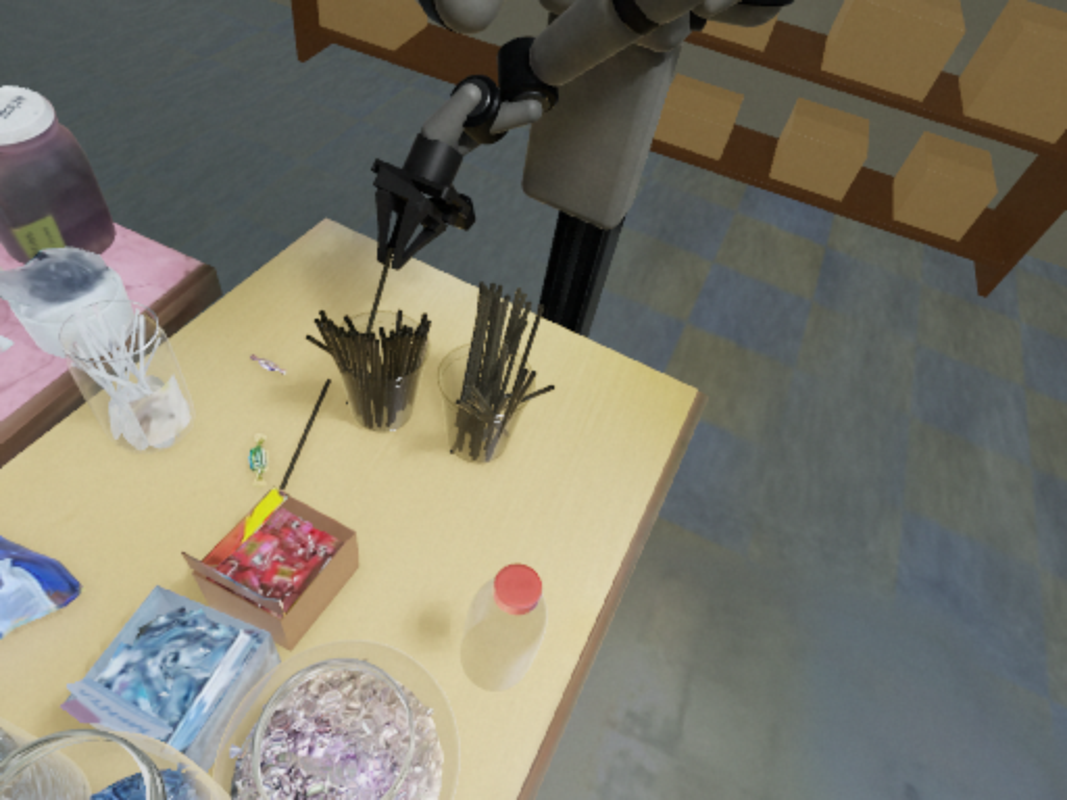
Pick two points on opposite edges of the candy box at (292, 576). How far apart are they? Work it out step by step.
True span ≈ 12.1 cm
Edge pixels: (233, 529), (328, 605)
Span in the image = √((328 - 233)² + (605 - 529)²) = 122 px
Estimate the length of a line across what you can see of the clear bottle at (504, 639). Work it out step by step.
True span ≈ 6.5 cm
Edge pixels: (465, 626), (537, 650)
Span in the image = √((537 - 465)² + (650 - 626)²) = 76 px
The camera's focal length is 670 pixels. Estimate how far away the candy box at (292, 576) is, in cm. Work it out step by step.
Depth = focal length · true span / span in the image = 670 · 12.1 / 122 = 66.5 cm
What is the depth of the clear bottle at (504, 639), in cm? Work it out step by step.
Depth = focal length · true span / span in the image = 670 · 6.5 / 76 = 57.3 cm
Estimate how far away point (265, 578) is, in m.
0.637
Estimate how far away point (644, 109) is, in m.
0.878
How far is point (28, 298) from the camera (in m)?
0.768
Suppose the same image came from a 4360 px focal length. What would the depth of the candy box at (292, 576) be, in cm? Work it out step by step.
Depth = focal length · true span / span in the image = 4360 · 12.1 / 122 = 432.4 cm
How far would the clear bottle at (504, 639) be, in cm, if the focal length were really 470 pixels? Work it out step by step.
Depth = focal length · true span / span in the image = 470 · 6.5 / 76 = 40.2 cm
